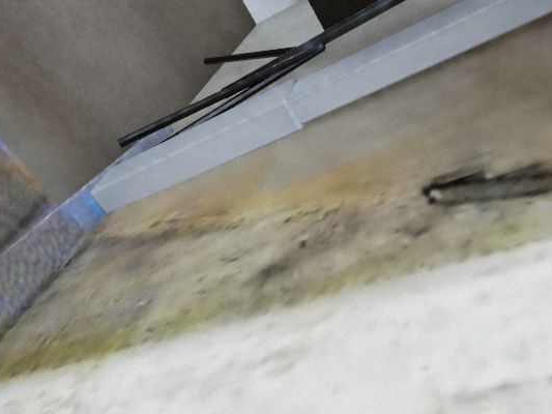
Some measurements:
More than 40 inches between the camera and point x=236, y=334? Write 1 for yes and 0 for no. 0
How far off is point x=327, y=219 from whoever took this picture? About 21.8 inches.
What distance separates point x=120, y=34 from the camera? Roughly 47.8 inches.
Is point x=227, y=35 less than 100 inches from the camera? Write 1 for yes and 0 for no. 1
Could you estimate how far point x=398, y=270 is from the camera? 17.0 inches or so.
